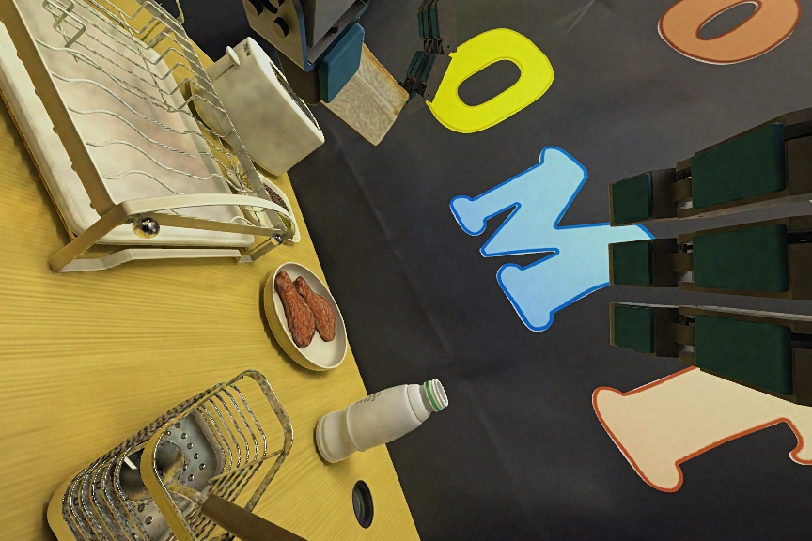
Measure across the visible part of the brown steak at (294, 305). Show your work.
Actual span: about 14.2 cm
Opposite edges: (283, 270), (308, 345)
Span in pixels = sqrt((308 - 283)^2 + (345 - 270)^2) = 79 px
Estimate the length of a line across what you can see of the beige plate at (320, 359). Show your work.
Actual span: about 20.8 cm
Opposite edges: (278, 266), (330, 369)
Span in pixels = sqrt((330 - 278)^2 + (369 - 266)^2) = 115 px
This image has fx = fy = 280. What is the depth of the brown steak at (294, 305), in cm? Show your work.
Distance from the camera = focal length * actual span / span in pixels = 280 * 14.2 / 79 = 50.3 cm
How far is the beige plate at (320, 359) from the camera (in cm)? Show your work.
Distance from the camera = focal length * actual span / span in pixels = 280 * 20.8 / 115 = 50.6 cm
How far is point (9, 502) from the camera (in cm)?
16.5
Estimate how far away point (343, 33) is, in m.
0.089
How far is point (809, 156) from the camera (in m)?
0.087
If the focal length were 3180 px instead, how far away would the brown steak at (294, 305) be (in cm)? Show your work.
Distance from the camera = focal length * actual span / span in pixels = 3180 * 14.2 / 79 = 571.6 cm
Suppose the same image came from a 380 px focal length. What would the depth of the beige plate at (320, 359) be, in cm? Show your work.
Distance from the camera = focal length * actual span / span in pixels = 380 * 20.8 / 115 = 68.7 cm
